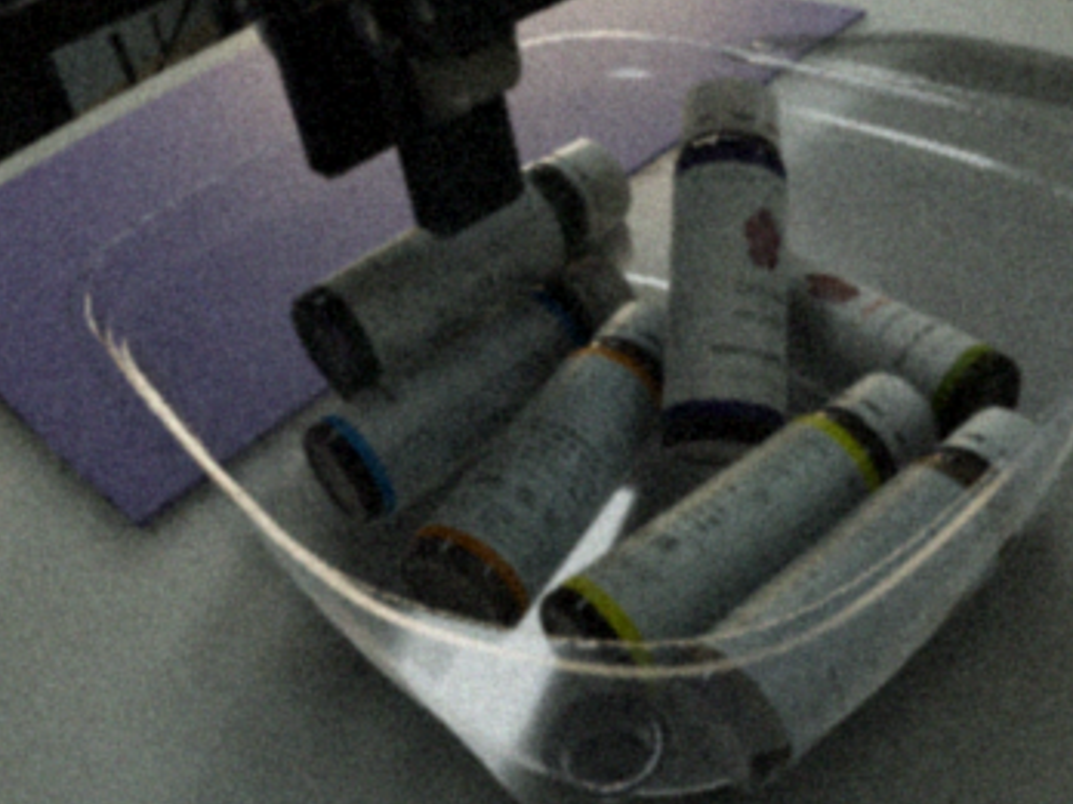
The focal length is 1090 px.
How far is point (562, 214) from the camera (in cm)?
22.9
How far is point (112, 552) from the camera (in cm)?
23.7
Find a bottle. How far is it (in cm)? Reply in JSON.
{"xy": [457, 552], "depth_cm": 17.8}
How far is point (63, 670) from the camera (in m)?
0.211
